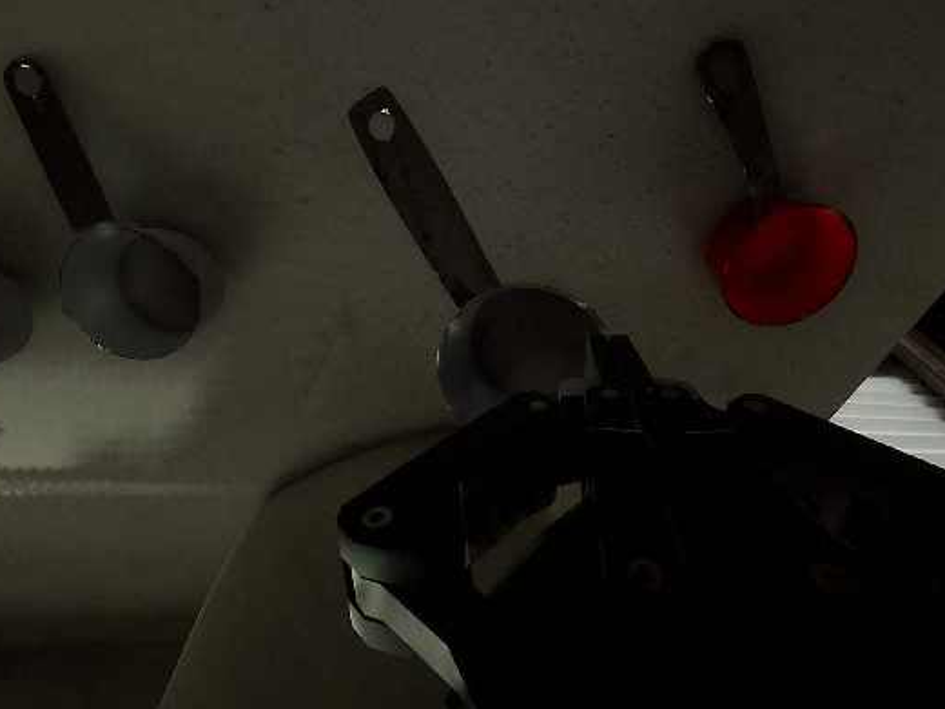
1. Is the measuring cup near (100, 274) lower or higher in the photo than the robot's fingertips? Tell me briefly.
In the photo, the measuring cup near (100, 274) appears higher than the robot's fingertips.
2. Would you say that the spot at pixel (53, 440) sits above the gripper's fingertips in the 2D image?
No.
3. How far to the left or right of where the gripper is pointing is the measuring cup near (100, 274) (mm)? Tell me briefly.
Close to 216 millimetres to the left.
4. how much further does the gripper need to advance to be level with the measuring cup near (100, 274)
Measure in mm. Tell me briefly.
Approximately 51 millimetres.
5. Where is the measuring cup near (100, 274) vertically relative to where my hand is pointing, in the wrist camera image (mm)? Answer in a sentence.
Jog 13 millimetres up.
